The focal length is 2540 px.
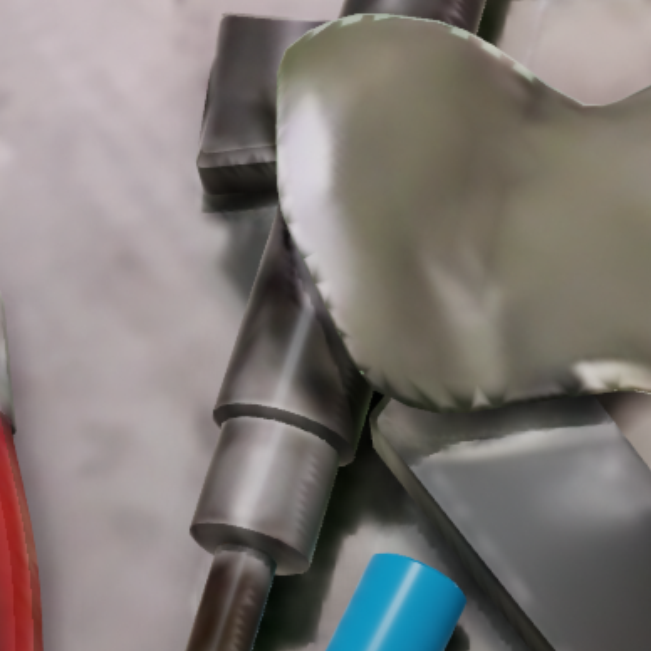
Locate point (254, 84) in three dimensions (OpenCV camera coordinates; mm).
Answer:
(-12, -42, 440)

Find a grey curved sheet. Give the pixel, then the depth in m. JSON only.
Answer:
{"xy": [408, 198], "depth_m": 0.405}

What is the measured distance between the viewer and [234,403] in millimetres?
402

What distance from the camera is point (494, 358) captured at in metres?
0.407

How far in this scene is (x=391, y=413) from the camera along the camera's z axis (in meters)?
0.412

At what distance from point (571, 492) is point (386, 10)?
3.44 inches

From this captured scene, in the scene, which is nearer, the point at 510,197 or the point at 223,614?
the point at 223,614

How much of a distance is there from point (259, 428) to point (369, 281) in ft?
0.095

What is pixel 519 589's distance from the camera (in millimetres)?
398

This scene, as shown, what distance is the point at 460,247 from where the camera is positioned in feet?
1.344

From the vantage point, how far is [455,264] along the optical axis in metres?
0.409

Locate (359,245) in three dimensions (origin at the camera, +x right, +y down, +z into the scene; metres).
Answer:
(0.005, -0.013, 0.401)

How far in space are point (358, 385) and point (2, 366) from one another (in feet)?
0.211

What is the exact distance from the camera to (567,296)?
41.0 cm

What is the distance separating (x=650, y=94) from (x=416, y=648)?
0.105 m

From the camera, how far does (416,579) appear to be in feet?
1.296

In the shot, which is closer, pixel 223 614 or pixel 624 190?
pixel 223 614
